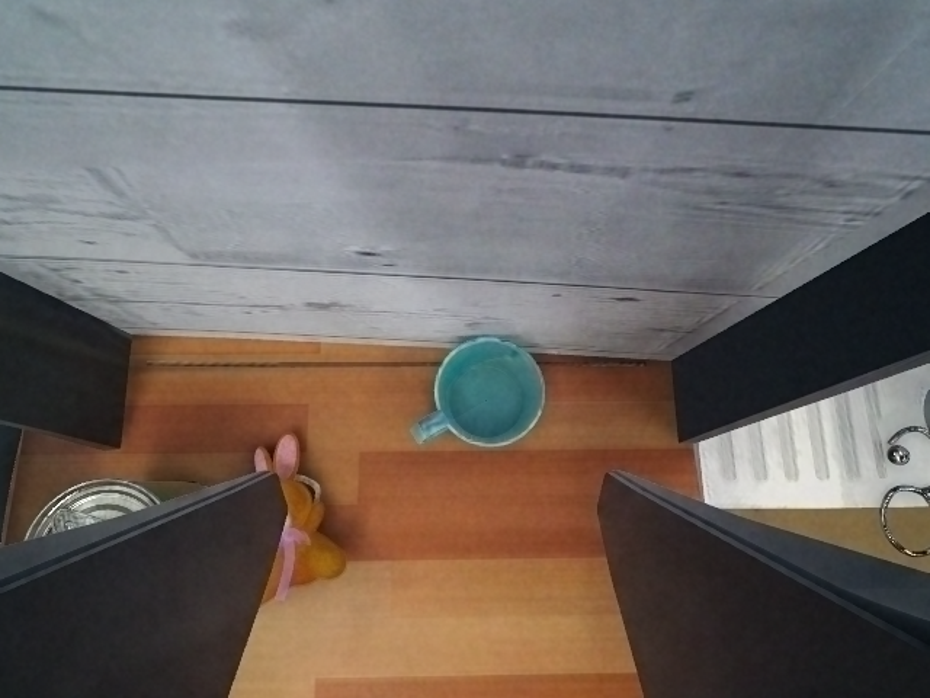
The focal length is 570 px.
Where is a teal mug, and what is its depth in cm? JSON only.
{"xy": [507, 381], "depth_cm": 34.2}
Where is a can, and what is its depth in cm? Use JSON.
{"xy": [183, 487], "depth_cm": 29.6}
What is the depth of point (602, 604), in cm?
31.7
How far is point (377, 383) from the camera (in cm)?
34.3
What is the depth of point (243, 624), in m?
0.089
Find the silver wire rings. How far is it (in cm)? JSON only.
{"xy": [887, 531], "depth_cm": 32.5}
